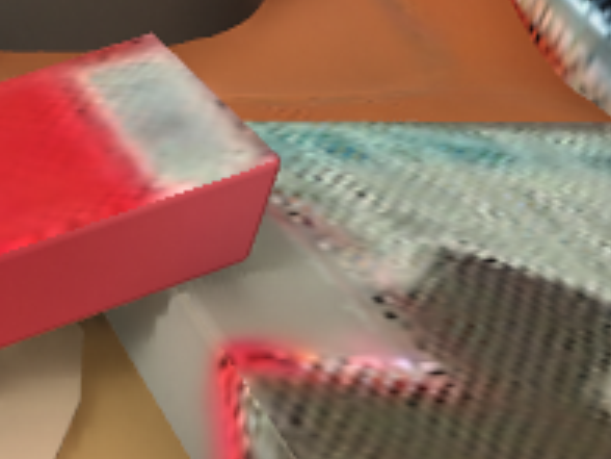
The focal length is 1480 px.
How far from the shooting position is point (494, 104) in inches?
8.52

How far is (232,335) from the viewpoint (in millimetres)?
119

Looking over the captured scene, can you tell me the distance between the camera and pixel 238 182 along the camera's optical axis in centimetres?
12.0

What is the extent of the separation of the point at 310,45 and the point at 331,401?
0.116 m

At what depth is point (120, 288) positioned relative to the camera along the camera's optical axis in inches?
4.71

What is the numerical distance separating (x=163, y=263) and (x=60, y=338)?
1.8 cm

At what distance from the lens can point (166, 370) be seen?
0.415ft

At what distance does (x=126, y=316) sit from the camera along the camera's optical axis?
0.440ft

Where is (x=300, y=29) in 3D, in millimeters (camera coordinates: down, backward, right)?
(-30, -225, -1)

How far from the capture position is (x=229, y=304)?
0.123 metres

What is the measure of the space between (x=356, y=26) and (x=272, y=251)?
0.104 meters

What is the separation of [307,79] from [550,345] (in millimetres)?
90

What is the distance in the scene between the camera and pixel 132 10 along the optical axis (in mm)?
203

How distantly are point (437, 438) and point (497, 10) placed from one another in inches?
5.74

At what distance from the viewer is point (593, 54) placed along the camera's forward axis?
233 millimetres

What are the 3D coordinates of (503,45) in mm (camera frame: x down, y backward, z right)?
(-29, -242, 31)

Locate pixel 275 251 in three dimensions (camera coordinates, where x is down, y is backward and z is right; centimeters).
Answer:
(0.2, -13.3, -0.3)
